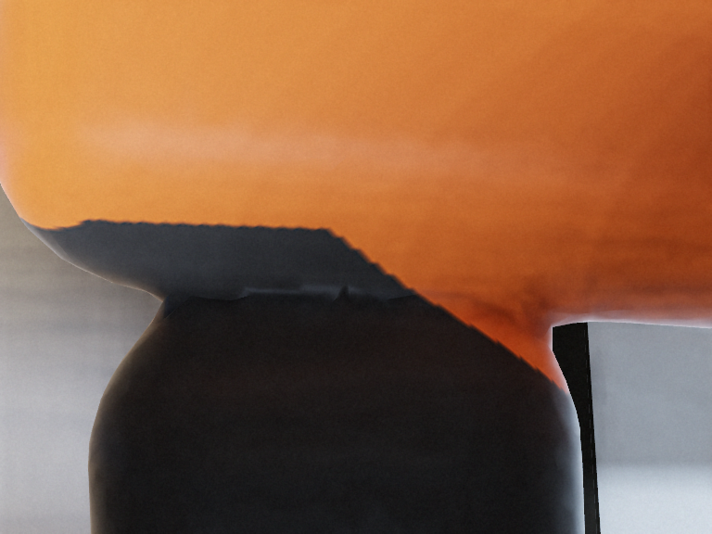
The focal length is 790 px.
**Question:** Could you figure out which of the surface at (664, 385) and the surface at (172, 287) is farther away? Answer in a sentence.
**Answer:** It would be the surface at (664, 385).

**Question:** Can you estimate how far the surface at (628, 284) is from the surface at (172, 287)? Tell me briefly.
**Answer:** Best guess: 3.9 centimeters.

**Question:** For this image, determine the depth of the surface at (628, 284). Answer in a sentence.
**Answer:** I'd say 6.5 centimeters.

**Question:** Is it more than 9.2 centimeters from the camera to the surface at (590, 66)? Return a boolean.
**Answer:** false

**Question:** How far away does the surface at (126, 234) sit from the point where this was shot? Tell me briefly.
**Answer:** 6.4 centimeters.

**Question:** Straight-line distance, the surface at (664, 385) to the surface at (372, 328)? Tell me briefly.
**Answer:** Best guess: 10.0 centimeters.

